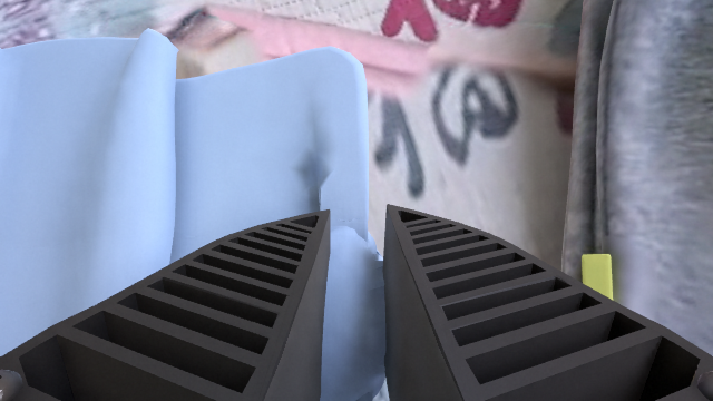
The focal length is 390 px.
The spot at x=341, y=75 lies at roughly 83 mm from the camera.
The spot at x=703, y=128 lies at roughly 156 mm from the camera.
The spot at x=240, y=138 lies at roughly 92 mm from the camera.
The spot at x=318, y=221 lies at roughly 62 mm from the camera.
